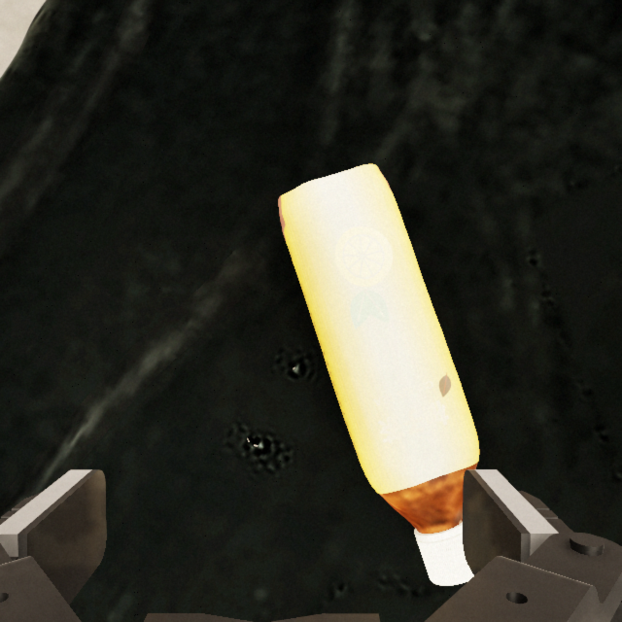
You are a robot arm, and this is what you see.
Is the gripper going to be short of the spot at pixel [78, 323] even after moving 10 centimetres in the direction it points?
yep

To line the hand up with the spot at pixel [78, 323], how far left or right, and how far up or down? Say it as you would aloud.
left by thirteen centimetres / up by three centimetres

Please report the up or down distance, in the wrist camera image, between the gripper's pointing line and the spot at pixel [85, 595]. Say it as you would aloud.
down by twelve centimetres

With respect to the gripper, is the spot at pixel [85, 595] located on the left or on the right?
left

From the fingertips, how would one move along the gripper's axes to arrive at the spot at pixel [238, 275]? Say it as you would aloud.
left by four centimetres / up by six centimetres / forward by twenty centimetres

